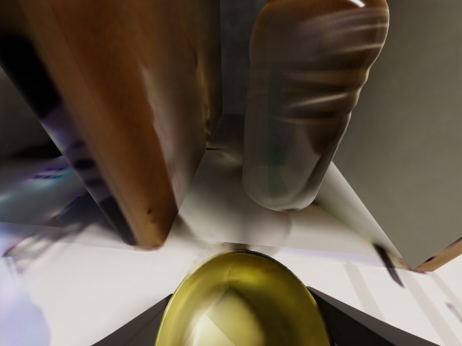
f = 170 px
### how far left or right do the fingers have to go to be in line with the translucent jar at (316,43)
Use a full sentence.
Compared with the fingertips, the translucent jar at (316,43) sits off to the side by 4.0 cm to the right.

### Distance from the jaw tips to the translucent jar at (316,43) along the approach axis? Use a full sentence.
For the fingertips to be even with the translucent jar at (316,43), the arm must advance 1.8 cm.

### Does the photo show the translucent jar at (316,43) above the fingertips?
Yes.

